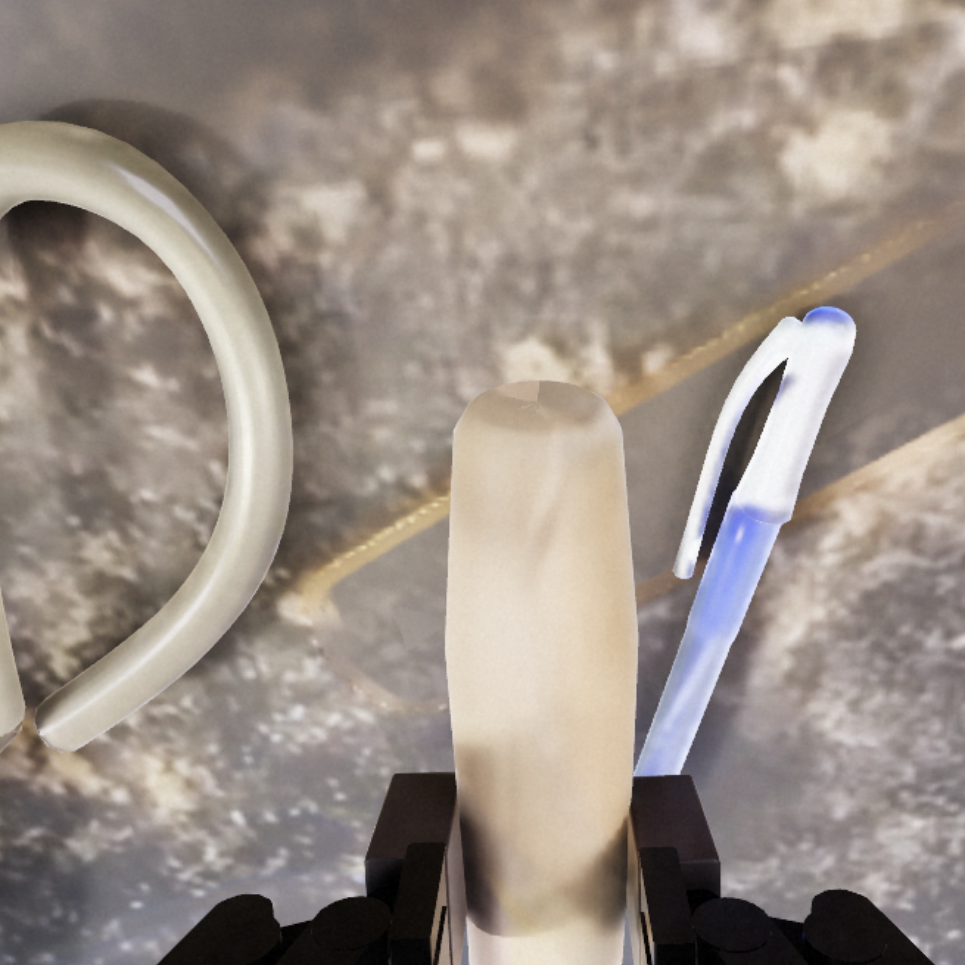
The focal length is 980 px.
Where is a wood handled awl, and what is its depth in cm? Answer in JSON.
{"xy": [520, 846], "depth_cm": 10.2}
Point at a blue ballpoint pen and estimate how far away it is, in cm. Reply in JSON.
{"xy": [688, 681], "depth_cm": 16.6}
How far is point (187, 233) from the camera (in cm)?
13.1
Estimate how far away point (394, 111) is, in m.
0.131
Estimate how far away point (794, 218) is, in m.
0.137
